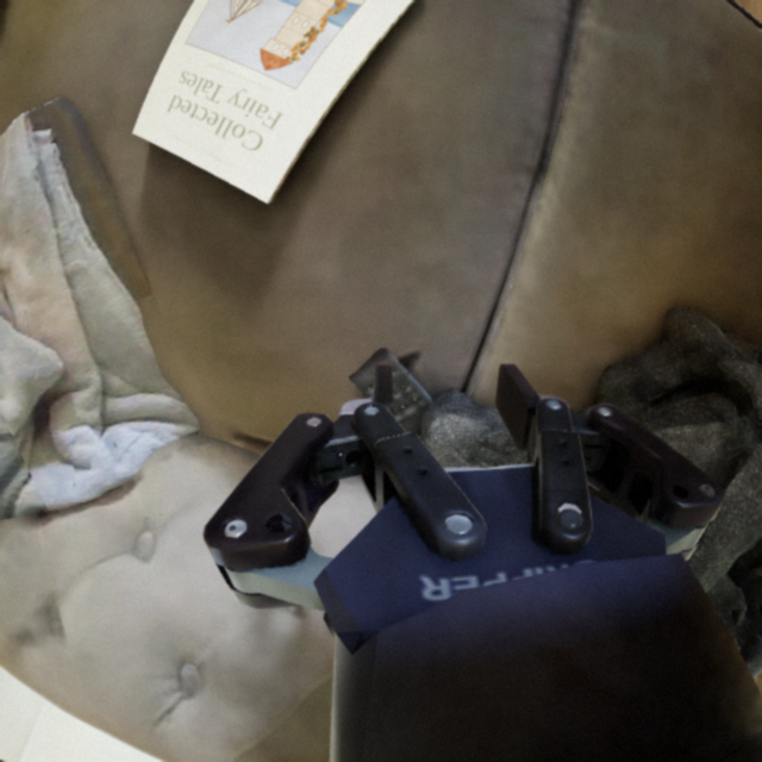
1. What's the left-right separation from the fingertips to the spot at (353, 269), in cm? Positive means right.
-4.9
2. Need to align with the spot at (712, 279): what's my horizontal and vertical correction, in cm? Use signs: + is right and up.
(24.4, 5.1)
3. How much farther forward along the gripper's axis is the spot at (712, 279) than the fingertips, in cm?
8.6
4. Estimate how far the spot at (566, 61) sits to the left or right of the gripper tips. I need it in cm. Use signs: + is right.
10.1
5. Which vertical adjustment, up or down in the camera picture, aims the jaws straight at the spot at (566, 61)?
up
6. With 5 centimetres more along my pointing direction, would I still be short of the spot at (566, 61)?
yes
